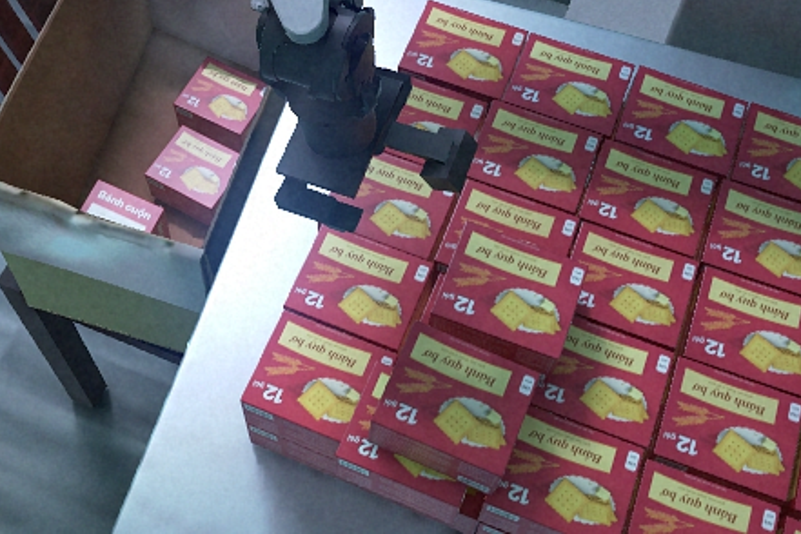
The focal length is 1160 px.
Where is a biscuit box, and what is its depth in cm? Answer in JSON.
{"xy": [458, 398], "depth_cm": 91.9}
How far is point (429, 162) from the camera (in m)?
0.860
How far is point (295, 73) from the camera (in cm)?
76.6
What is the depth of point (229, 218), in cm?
127.6
